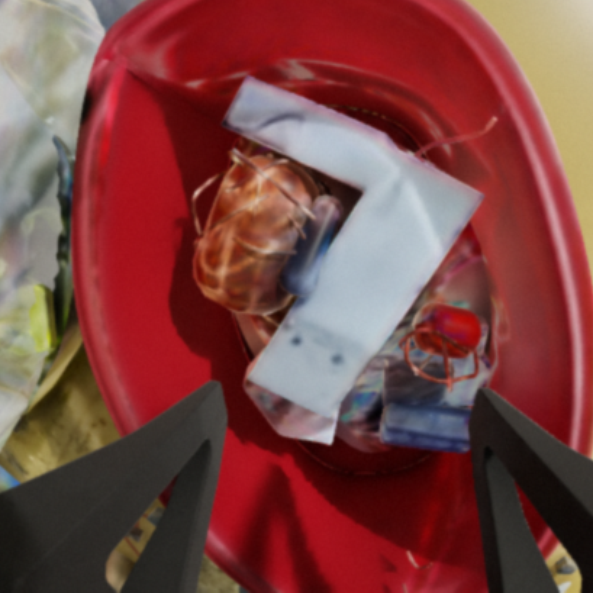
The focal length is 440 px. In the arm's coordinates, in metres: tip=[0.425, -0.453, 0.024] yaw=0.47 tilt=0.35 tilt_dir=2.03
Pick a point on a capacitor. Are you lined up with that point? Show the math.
Capacitor: pixel (419, 421)
Where the gripper would land: (348, 388)
Error right in the picture: about 0.026 m
Error up in the picture: about -0.027 m
Picture right, in the arm's axes = (cos(yaw), sin(yaw)) = (cos(0.47), sin(0.47)) = (0.892, 0.453)
Picture up, in the arm's axes = (-sin(yaw), cos(yaw)) = (-0.453, 0.892)
Move = error right * picture right + error up * picture up = 0.026 * (0.892, 0.453) + (-0.027) * (-0.453, 0.892) = (0.035, -0.012) m
Goal = tip + move = (0.425, -0.453) + (0.035, -0.012) = (0.460, -0.465) m
Length of the move = sqrt(0.035^2 + (-0.012)^2) = 0.037 m
Lined up (within 0.02 m)? 0.037 >= 0.02, so no
